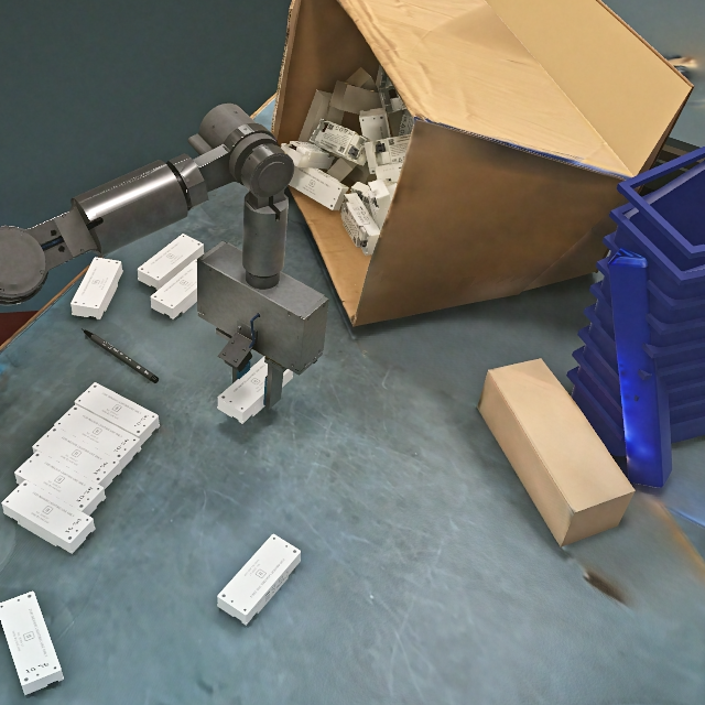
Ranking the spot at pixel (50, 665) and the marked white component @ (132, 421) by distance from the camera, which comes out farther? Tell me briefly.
The marked white component @ (132, 421).

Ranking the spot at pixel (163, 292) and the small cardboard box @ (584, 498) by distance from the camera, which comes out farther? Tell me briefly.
The spot at pixel (163, 292).

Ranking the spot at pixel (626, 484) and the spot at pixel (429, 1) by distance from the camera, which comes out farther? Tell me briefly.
The spot at pixel (429, 1).

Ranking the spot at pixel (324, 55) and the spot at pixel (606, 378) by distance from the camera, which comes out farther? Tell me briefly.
The spot at pixel (324, 55).

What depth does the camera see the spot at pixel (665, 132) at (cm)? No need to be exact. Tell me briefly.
About 128 cm.

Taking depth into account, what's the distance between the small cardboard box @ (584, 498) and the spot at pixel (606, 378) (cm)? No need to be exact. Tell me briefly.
About 16 cm, straight-line.

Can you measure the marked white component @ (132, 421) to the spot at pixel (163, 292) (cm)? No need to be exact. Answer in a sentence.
It comes to 22 cm.

